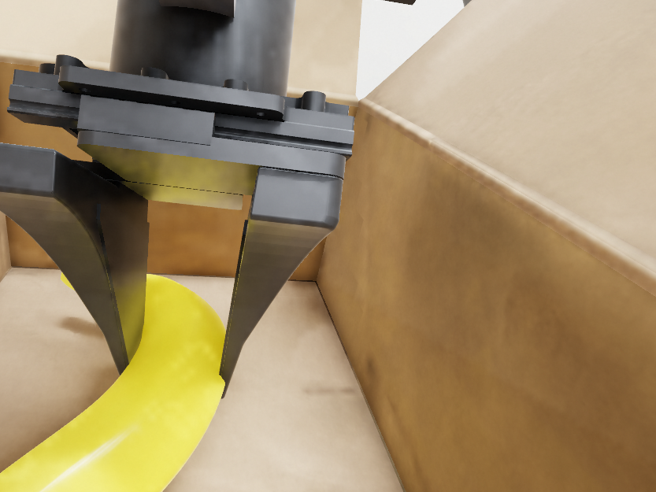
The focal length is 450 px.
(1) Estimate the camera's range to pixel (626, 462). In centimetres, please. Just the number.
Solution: 10.3
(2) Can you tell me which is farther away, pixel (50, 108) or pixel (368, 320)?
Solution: pixel (368, 320)
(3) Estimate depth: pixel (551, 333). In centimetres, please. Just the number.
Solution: 12.5
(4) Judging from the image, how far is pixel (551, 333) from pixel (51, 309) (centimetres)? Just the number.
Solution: 24.4
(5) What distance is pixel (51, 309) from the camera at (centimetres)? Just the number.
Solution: 24.3
